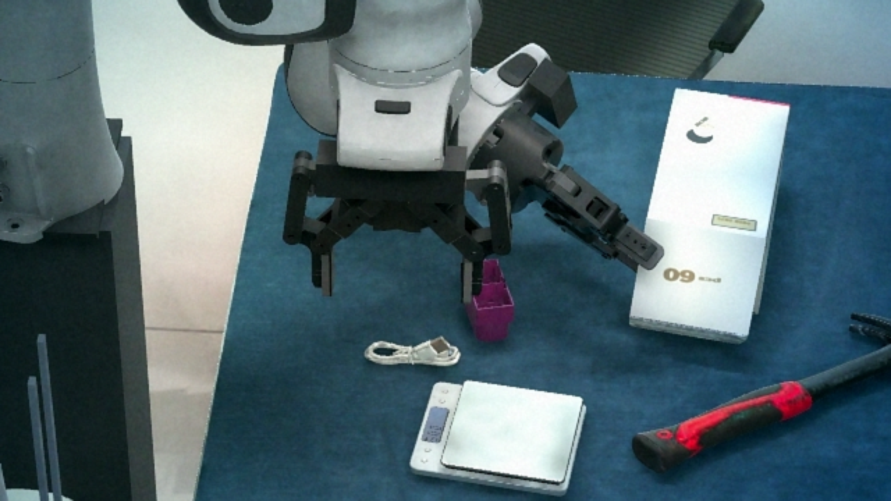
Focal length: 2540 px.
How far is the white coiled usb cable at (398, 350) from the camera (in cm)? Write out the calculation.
Real span ~ 7.7 cm
Opposite edges: (364, 350), (458, 350)
Span in pixels = 458 - 364 = 94 px
Distance = focal length * real span / span in pixels = 2540 * 7.7 / 94 = 208.1 cm
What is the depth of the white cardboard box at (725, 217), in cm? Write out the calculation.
Real span ~ 10.3 cm
Opposite edges: (648, 205), (772, 225)
Span in pixels = sqrt((772 - 648)**2 + (225 - 205)**2) = 126 px
Distance = focal length * real span / span in pixels = 2540 * 10.3 / 126 = 207.6 cm
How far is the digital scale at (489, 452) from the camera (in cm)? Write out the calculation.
Real span ~ 12.4 cm
Opposite edges: (421, 423), (577, 447)
Span in pixels = sqrt((577 - 421)**2 + (447 - 423)**2) = 158 px
Distance = focal length * real span / span in pixels = 2540 * 12.4 / 158 = 199.3 cm
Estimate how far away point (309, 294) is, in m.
2.140
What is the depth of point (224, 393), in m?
2.041
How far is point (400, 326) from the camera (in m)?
2.110
